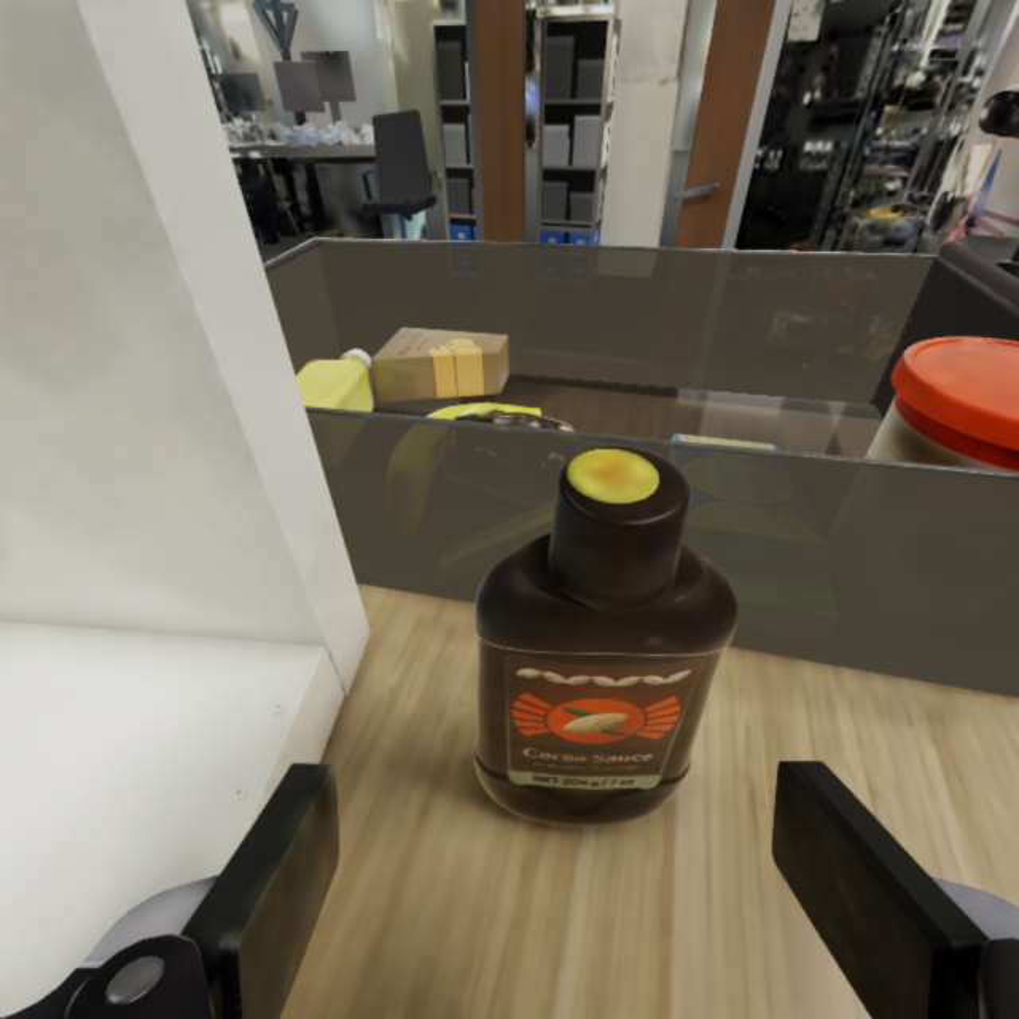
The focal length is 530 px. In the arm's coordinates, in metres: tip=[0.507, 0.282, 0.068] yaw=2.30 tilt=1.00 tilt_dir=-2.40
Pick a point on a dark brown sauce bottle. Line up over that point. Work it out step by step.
Dark brown sauce bottle: pixel (639, 709)
Going straight down, the gripper lands at: (540, 912)
Offset right in the picture ≈ 0.027 m
Offset up in the picture ≈ 0.029 m
Picture right, in the arm's axes = (cos(yaw), sin(yaw)) = (cos(2.30), sin(2.30)) = (-0.666, 0.746)
Picture up, in the arm's axes = (-sin(yaw), cos(yaw)) = (-0.746, -0.666)
Move = offset right · picture right + offset up · picture up = 0.027 · (-0.666, 0.746) + 0.029 · (-0.746, -0.666) = (-0.040, 0.001) m
Target = tip + move = (0.507, 0.282) + (-0.040, 0.001) = (0.467, 0.283) m
Distance to move = √((-0.040)² + 0.001²) = 0.040 m
Lined up before moving (within 0.02 m)? 0.040 ≥ 0.02, so no
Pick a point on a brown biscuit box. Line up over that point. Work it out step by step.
Brown biscuit box: pixel (395, 379)
Going straight down, the gripper lands at: (540, 912)
Offset right in the picture ≈ -0.107 m
Offset up in the picture ≈ 0.362 m
Picture right, in the arm's axes = (cos(yaw), sin(yaw)) = (cos(2.30), sin(2.30)) = (-0.666, 0.746)
Picture up, in the arm's axes = (-sin(yaw), cos(yaw)) = (-0.746, -0.666)
Move = offset right · picture right + offset up · picture up = -0.107 · (-0.666, 0.746) + 0.362 · (-0.746, -0.666) = (-0.199, -0.321) m
Target = tip + move = (0.507, 0.282) + (-0.199, -0.321) = (0.308, -0.039) m
Distance to move = √((-0.199)² + (-0.321)²) = 0.378 m
Lined up before moving (within 0.02 m)? 0.378 ≥ 0.02, so no
